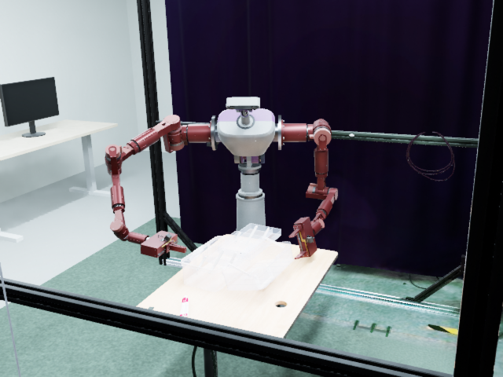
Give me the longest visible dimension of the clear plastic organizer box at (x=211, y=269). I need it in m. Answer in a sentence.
The longest measurement of the clear plastic organizer box at (x=211, y=269) is around 0.48 meters.

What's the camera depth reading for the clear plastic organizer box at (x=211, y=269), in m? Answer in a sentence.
The estimated depth of the clear plastic organizer box at (x=211, y=269) from the camera is 2.09 meters.

